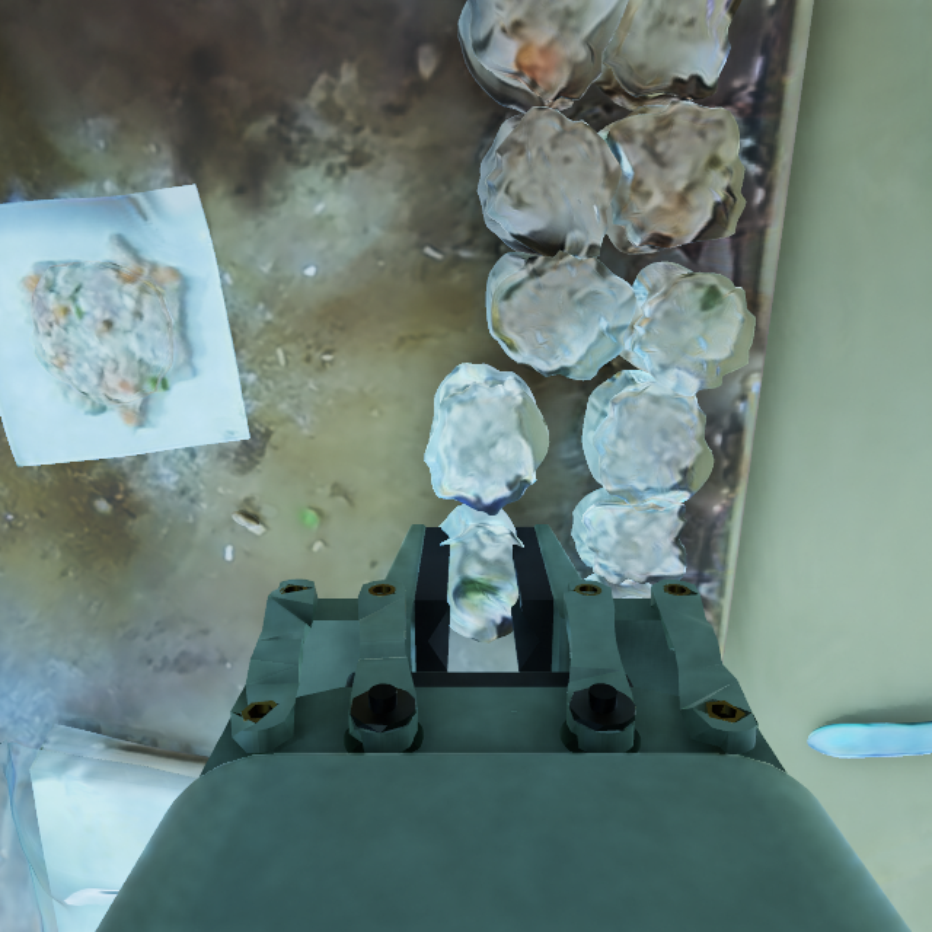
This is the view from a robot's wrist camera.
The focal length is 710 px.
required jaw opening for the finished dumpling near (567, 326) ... 3.9 cm
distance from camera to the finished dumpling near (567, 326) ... 19.0 cm
